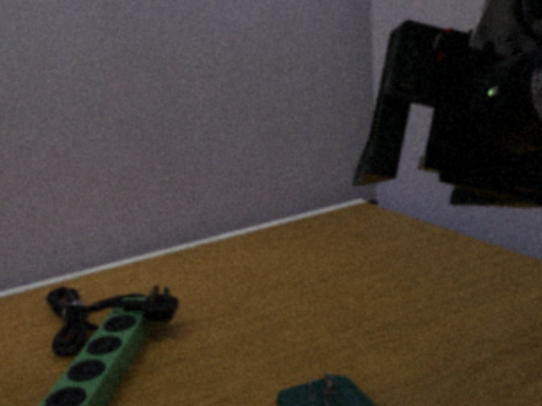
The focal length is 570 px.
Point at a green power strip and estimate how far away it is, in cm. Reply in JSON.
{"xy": [77, 396], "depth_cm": 48.8}
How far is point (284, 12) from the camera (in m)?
0.859
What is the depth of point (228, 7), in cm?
82.8
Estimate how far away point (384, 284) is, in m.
0.668
